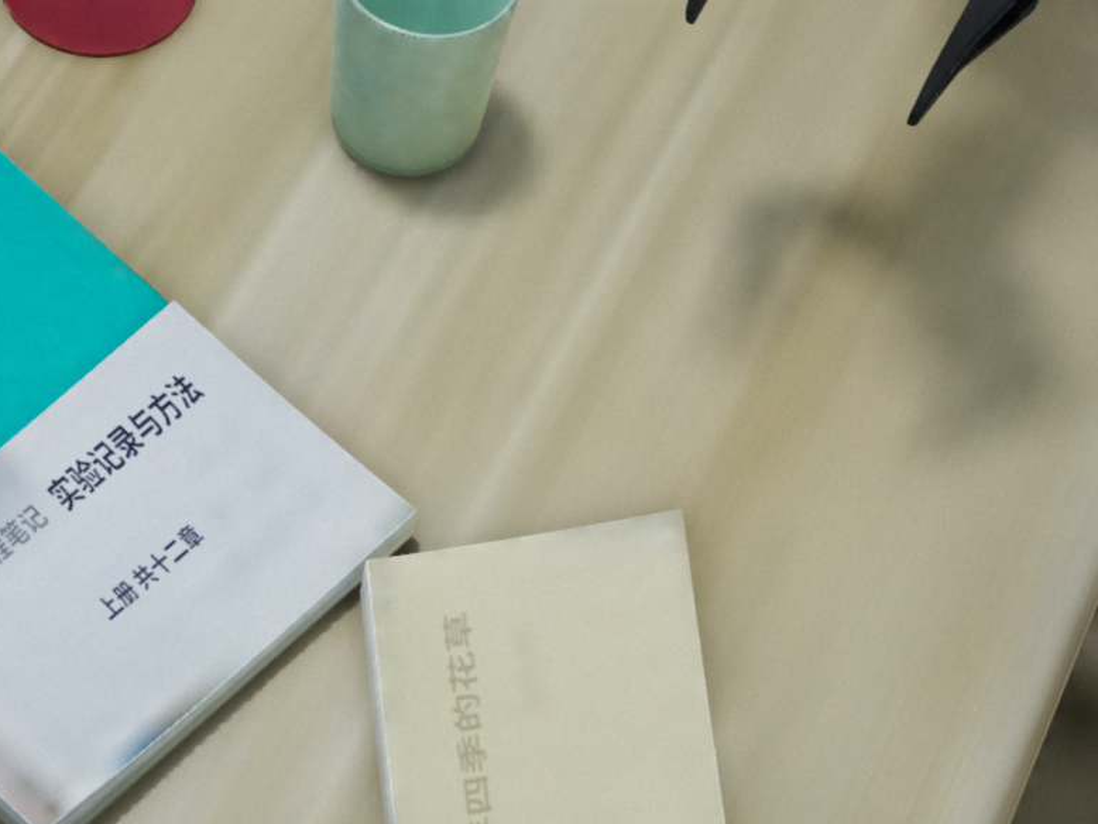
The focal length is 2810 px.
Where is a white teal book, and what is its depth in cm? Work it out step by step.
Location: (229, 552)
Opposite edges: (7, 442), (232, 696)
Apparent span = sqrt((232 - 7)**2 + (696 - 442)**2) = 339 px
True span ~ 14.2 cm
Distance from the camera = focal length * true span / apparent span = 2810 * 14.2 / 339 = 117.7 cm
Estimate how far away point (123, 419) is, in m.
1.15
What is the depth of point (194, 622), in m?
1.11
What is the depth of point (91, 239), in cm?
119.6
